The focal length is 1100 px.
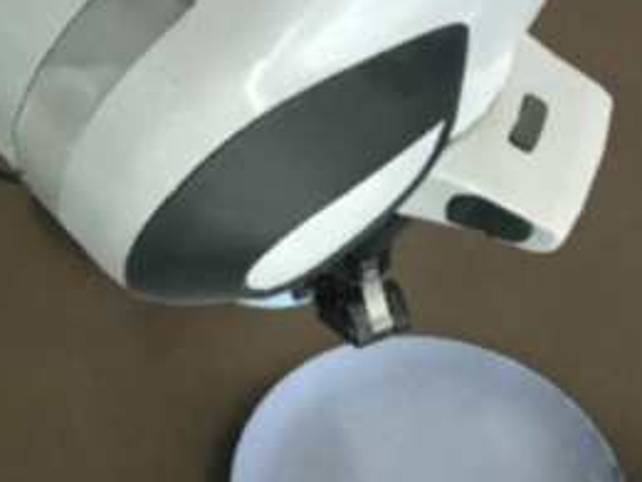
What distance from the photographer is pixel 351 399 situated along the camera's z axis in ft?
2.233

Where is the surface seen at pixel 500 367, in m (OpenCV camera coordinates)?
(0.109, 0.078, 0.683)

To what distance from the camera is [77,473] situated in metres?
0.656

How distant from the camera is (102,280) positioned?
2.452 feet

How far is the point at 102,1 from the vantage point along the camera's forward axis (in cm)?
26.2

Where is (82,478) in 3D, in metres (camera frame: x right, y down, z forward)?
(-0.145, 0.145, 0.654)

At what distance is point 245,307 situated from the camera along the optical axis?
73.5 cm

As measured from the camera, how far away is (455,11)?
11.41 inches

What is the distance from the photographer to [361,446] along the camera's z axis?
0.662 m

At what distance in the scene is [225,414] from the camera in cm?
68.4

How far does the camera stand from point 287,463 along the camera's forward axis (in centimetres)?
65.2
